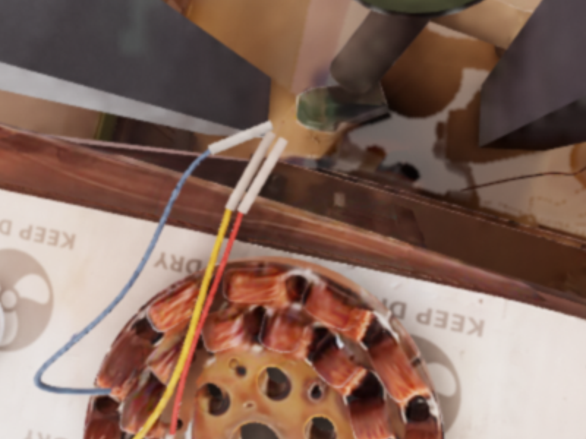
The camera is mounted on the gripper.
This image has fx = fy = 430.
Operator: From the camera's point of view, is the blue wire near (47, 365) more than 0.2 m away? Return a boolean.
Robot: False
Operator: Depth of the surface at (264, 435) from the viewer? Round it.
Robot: 0.19 m
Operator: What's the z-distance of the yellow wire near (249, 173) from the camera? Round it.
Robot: 0.16 m
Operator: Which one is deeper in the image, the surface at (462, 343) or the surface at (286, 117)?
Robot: The surface at (286, 117)
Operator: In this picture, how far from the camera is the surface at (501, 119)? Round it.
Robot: 0.63 m
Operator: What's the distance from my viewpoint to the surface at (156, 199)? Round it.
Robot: 0.20 m
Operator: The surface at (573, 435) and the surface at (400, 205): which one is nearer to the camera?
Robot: The surface at (573, 435)
